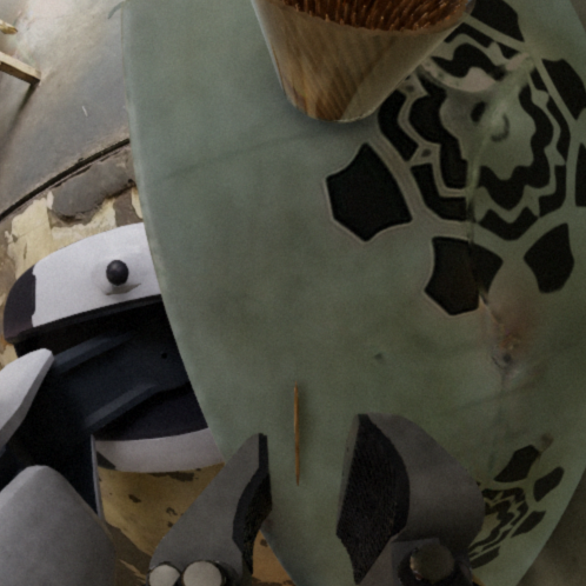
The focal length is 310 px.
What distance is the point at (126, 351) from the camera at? 0.622 m.
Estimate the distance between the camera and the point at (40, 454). 0.381 m.
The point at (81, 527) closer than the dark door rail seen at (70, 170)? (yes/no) Yes.
